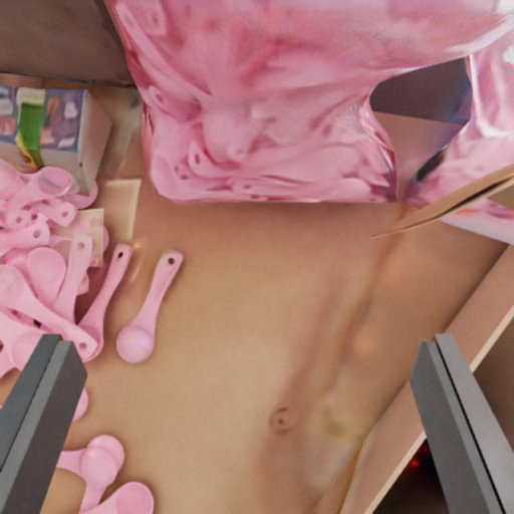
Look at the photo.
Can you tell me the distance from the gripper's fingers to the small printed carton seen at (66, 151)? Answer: 339 mm
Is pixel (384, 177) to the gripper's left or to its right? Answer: Right
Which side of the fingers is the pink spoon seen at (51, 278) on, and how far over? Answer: 187 mm to the left
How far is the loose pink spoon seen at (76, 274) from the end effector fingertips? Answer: 321 mm
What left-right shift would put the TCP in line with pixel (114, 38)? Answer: 101 mm to the left
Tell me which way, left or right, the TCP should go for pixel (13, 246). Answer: Left
